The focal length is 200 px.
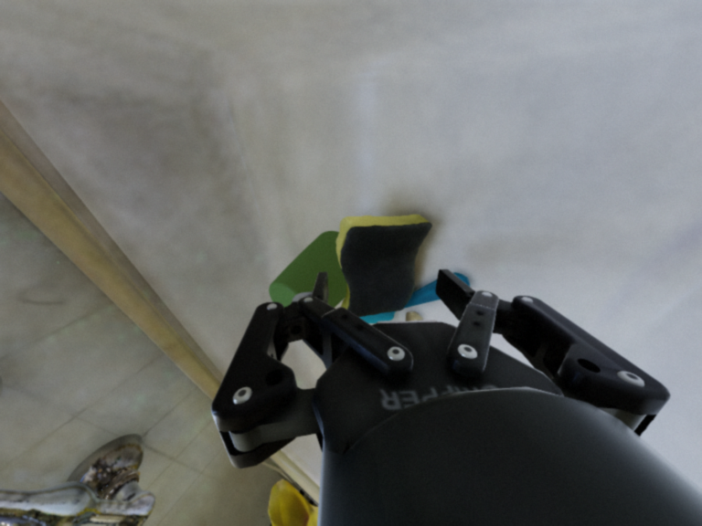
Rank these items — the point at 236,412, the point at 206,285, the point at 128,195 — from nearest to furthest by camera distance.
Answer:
the point at 236,412
the point at 128,195
the point at 206,285

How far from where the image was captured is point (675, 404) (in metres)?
0.116

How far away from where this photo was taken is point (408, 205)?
0.585ft

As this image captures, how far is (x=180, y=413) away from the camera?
0.357m

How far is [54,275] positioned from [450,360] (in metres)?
0.355

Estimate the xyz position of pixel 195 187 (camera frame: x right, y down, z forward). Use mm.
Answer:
(-185, -89, 242)

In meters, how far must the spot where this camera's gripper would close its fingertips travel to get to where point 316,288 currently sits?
0.063

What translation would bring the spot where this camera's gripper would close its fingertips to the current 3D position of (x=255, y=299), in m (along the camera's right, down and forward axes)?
(-0.194, 0.056, 0.191)

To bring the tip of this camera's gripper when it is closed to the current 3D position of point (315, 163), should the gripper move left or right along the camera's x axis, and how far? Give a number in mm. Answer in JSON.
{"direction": "left", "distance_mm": 60}

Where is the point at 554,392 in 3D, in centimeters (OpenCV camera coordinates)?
(6.5, 4.1, 6.5)

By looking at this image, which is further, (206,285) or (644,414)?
(206,285)

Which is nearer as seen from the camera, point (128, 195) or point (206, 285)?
point (128, 195)

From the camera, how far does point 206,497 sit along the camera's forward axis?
1.538ft

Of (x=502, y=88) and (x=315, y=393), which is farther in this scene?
(x=502, y=88)

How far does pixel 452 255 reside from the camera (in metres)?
0.182

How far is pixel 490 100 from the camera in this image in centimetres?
12.0

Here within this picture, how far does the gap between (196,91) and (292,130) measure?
0.338ft

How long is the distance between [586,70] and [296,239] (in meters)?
0.273

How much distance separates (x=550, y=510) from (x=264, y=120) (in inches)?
10.95

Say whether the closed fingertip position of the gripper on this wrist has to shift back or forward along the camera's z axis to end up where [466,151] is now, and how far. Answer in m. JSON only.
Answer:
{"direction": "back", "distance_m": 0.034}

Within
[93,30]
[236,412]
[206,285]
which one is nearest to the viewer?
[236,412]

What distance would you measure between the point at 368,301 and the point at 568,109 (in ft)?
0.606

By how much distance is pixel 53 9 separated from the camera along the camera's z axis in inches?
5.03

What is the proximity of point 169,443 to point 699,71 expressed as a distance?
2.179 feet

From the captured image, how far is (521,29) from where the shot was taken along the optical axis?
99 mm

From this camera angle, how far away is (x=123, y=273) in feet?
0.761

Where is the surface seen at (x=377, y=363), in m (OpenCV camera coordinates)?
(0.009, 0.035, 0.071)
